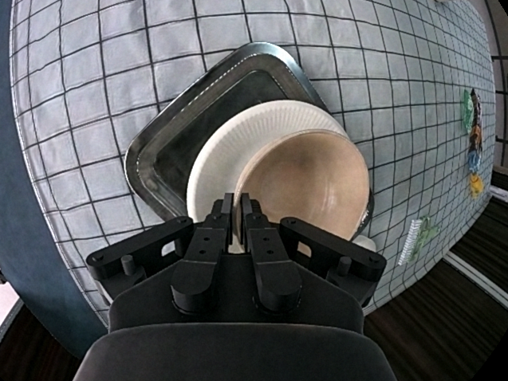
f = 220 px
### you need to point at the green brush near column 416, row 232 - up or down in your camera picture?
down

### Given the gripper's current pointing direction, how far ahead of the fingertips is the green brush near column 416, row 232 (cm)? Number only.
11.5

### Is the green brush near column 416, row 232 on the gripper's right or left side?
right

